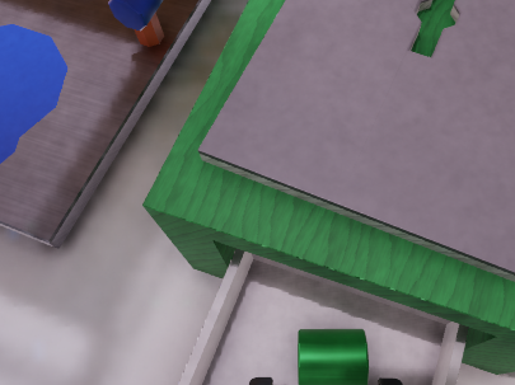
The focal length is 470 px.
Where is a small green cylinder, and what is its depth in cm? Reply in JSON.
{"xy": [331, 356], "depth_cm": 17.7}
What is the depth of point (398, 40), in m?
0.169
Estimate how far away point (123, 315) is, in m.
0.218
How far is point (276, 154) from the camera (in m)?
0.153
